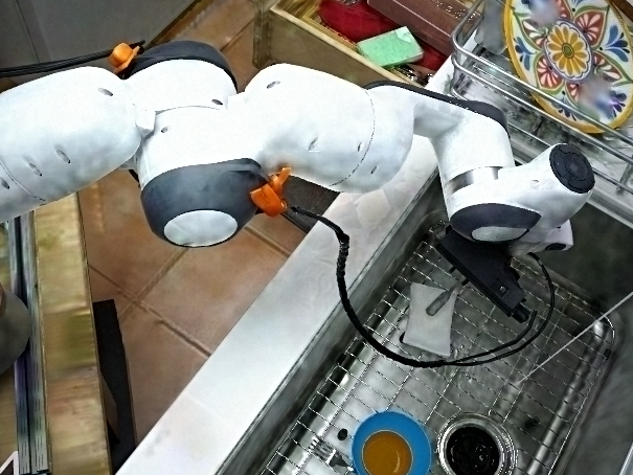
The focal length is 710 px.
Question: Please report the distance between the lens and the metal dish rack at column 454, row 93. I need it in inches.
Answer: 42.1 inches

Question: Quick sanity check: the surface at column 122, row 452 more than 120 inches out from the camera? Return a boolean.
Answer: False

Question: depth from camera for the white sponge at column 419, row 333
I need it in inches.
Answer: 44.4 inches

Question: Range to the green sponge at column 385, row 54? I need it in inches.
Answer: 50.7 inches

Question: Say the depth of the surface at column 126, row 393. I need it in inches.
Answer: 63.4 inches

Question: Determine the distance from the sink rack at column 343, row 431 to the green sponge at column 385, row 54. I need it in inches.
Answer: 26.2 inches

